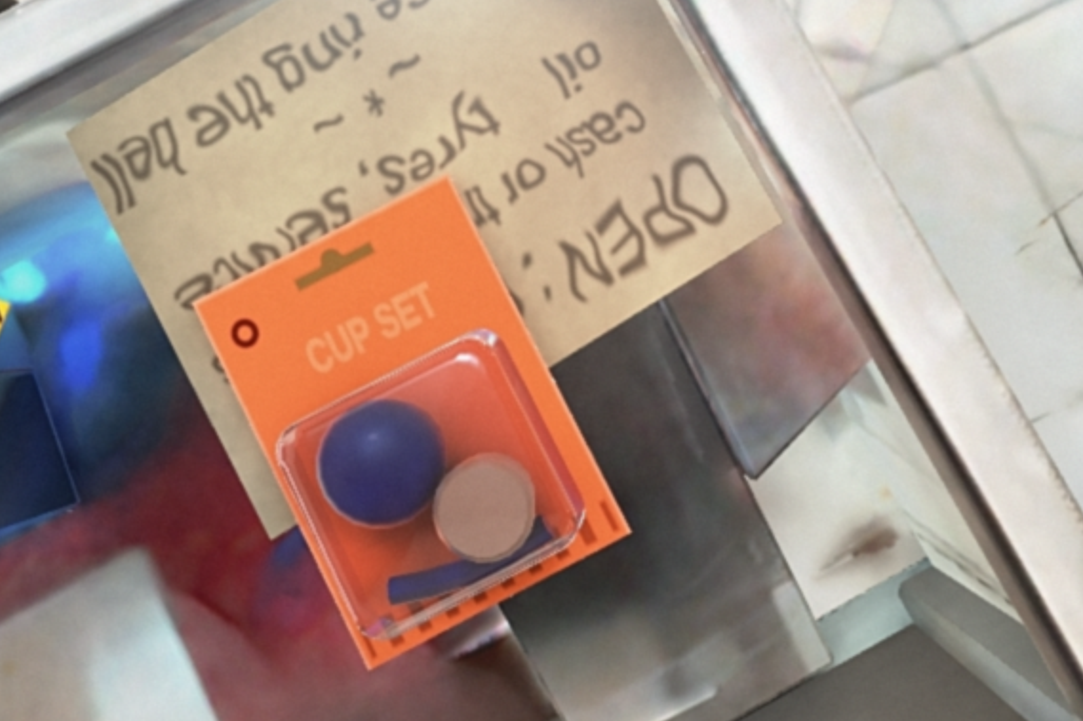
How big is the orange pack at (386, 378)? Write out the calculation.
True size ≈ 12.0 cm
Edges: (315, 239), (500, 601)
Size in the image = √((500 − 315)² + (601 − 239)²) = 407 px
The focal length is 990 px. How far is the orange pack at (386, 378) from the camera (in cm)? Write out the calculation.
Distance from the camera = focal length × true size / size in the image = 990 × 12.0 / 407 = 29.2 cm
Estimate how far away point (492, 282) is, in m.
0.30
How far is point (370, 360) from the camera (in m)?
0.29
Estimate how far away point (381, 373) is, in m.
0.29
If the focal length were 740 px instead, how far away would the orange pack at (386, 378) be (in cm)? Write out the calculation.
Distance from the camera = focal length × true size / size in the image = 740 × 12.0 / 407 = 21.8 cm
